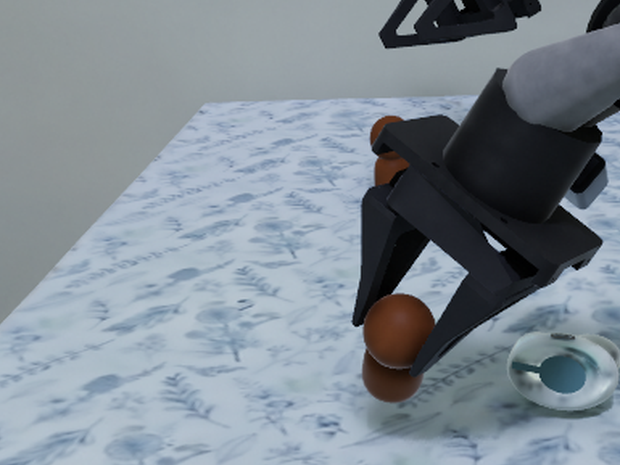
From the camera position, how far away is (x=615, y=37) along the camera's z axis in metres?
0.485

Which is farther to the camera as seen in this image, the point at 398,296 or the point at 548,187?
the point at 398,296

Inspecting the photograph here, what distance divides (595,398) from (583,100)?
0.669 ft

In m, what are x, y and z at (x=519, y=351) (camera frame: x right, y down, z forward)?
(0.112, 0.064, 0.665)

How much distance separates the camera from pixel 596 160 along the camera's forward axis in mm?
614

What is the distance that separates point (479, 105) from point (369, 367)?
0.152 meters

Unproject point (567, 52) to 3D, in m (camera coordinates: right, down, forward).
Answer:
(0.105, -0.074, 0.504)

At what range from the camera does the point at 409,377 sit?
61.9 centimetres

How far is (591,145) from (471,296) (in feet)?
0.277

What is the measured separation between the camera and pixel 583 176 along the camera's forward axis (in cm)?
61.4

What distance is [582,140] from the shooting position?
0.528m

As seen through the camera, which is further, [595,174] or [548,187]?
[595,174]

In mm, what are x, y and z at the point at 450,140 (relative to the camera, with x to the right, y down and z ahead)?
(64, -42, 565)

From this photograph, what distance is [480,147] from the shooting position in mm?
539

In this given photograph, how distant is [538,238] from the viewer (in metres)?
0.539

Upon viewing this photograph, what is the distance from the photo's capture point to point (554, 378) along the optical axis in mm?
655

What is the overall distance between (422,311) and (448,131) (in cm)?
8.7

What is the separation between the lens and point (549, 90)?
0.510 m

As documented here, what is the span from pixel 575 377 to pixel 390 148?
17.3 cm

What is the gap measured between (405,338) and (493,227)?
8.3 centimetres
